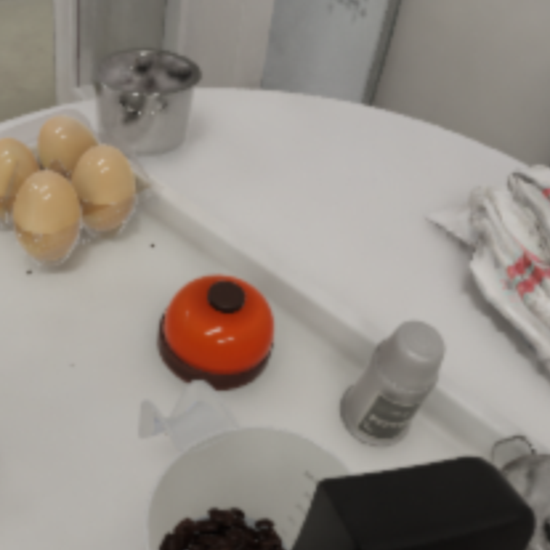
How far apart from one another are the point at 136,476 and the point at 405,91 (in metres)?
0.843

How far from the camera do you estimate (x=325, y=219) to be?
18.44 inches

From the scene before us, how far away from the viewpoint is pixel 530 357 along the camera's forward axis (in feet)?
1.318

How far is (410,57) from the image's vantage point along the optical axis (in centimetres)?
90.3

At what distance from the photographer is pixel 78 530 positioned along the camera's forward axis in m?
0.244

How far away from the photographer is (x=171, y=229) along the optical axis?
1.333ft

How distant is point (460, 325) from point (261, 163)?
0.748ft

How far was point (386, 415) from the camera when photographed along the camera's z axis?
0.983ft

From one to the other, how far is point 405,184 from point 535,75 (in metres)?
0.414

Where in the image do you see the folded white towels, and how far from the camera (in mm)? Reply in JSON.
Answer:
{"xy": [500, 232], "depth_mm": 413}

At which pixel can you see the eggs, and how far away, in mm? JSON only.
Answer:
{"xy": [70, 163], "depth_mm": 331}

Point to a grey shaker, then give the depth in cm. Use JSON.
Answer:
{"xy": [394, 391], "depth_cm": 28.7}

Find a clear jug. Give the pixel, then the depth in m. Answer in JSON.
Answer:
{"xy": [211, 460], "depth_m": 0.222}

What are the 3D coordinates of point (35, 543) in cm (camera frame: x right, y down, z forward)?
(-10.7, 13.2, 23.3)

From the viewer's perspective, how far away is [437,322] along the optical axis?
0.408m

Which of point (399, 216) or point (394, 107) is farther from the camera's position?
point (394, 107)

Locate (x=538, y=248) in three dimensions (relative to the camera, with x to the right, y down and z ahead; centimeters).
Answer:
(20.1, -1.7, 40.1)

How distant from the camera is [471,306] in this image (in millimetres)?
428

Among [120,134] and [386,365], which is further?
[120,134]

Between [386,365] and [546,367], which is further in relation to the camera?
[546,367]

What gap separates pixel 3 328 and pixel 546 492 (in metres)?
0.324
